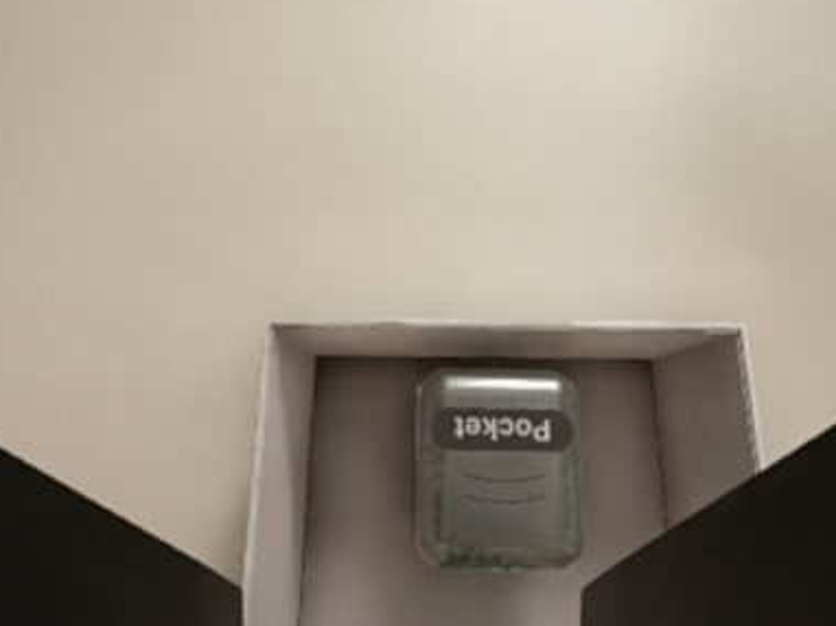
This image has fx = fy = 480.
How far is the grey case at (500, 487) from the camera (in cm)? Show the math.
Physical span ≈ 4.6 cm
Endpoints: (500, 370), (500, 571)
Span in the image = 571 − 370 = 201 px
Distance from the camera = focal length × physical span / span in the image = 480 × 4.6 / 201 = 11.0 cm
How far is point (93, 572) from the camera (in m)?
0.044
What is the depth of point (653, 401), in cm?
15.4
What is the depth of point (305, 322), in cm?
11.4
